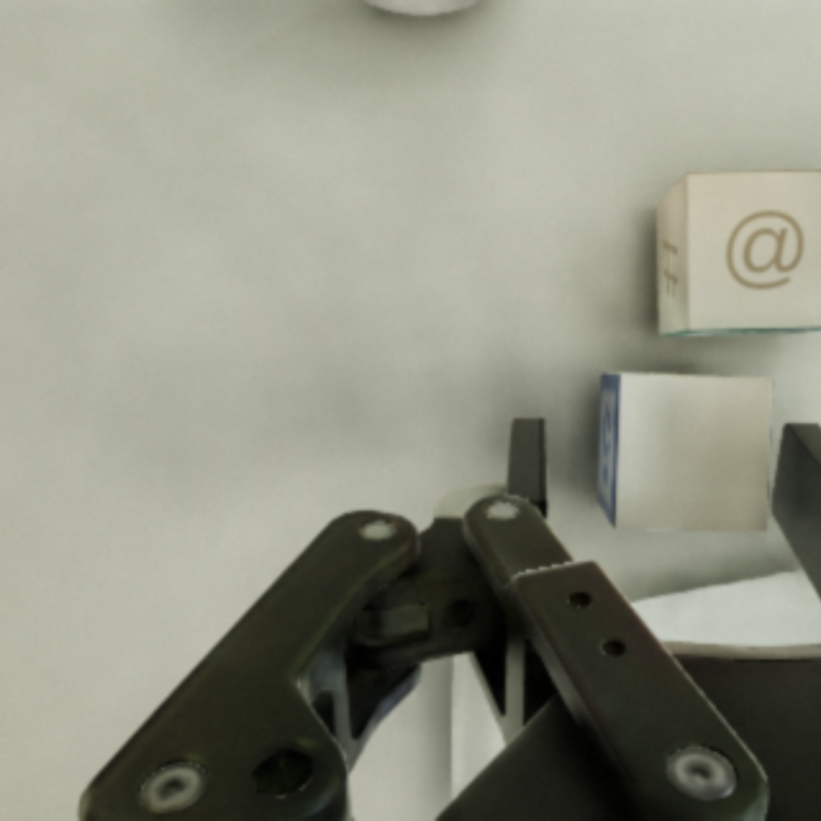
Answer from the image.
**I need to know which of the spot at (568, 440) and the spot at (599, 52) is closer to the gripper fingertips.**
the spot at (568, 440)

